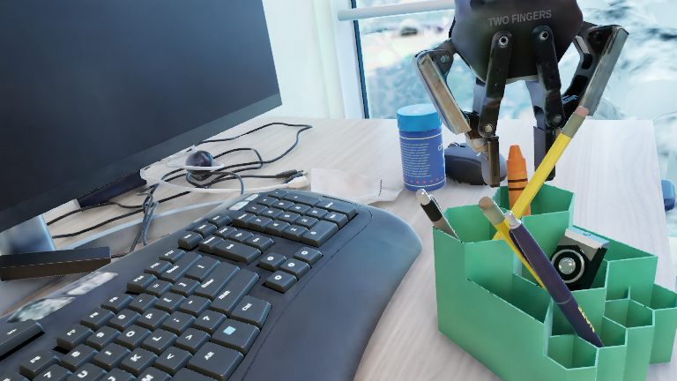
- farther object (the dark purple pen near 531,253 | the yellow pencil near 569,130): The yellow pencil
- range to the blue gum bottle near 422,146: 22.0 in
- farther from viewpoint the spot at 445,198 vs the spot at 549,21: The spot at 445,198
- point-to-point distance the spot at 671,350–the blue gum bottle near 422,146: 12.6 in
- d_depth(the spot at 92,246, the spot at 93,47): 3.1 in
